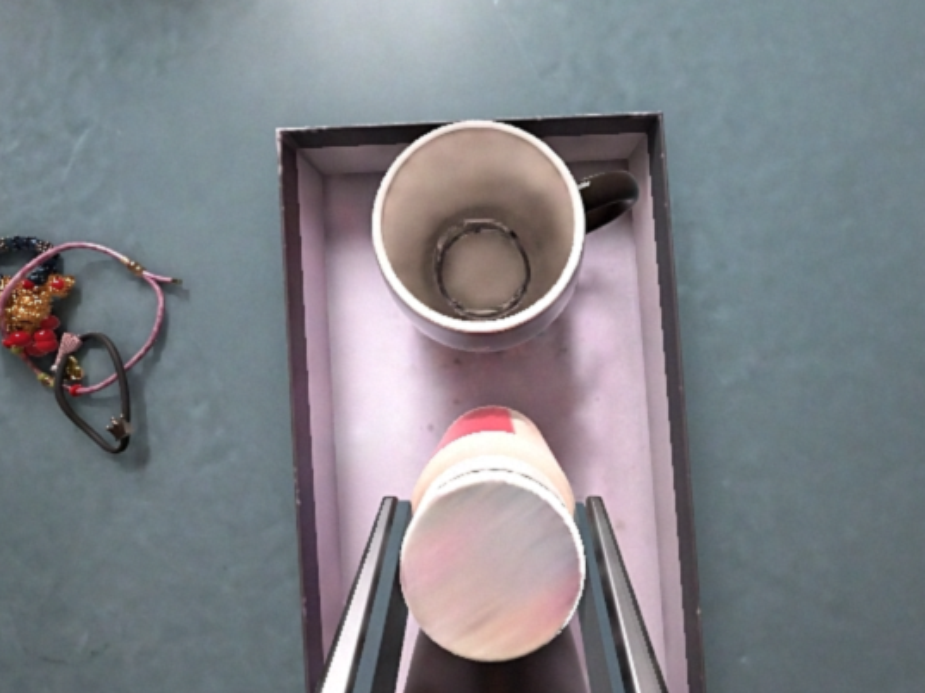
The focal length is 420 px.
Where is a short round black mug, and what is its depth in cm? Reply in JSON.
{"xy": [403, 219], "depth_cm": 18.9}
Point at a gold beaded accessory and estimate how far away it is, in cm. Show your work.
Location: (28, 318)
Opposite edges: (24, 354), (41, 286)
Size in the image = sqrt((41 - 24)^2 + (354 - 286)^2) = 70 px
Actual size ≈ 3.6 cm
Depth = focal length * actual size / size in the image = 420 * 3.6 / 70 = 21.6 cm
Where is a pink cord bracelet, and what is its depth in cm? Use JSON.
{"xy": [0, 307], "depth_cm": 20.1}
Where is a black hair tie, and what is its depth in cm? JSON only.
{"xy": [124, 428], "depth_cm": 20.7}
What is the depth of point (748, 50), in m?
0.22
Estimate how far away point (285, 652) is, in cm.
21.8
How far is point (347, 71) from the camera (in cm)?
22.3
